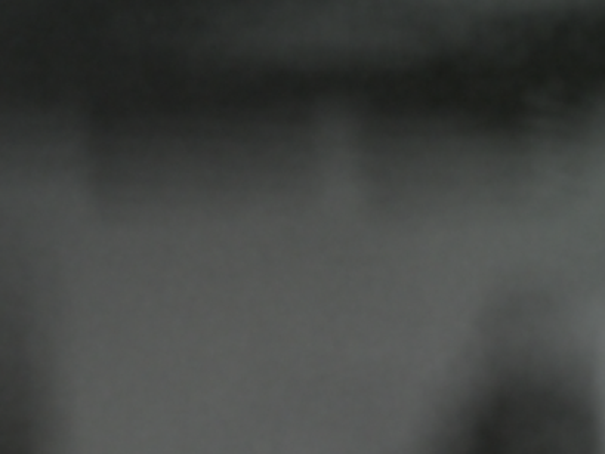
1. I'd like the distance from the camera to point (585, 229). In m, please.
0.217 m.
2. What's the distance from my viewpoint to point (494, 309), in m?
0.219 m.
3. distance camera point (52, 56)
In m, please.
0.216 m.
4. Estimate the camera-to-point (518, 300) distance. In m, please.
0.219 m.
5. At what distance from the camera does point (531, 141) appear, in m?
0.215 m.
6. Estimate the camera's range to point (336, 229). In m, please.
0.218 m.
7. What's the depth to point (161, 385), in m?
0.222 m.
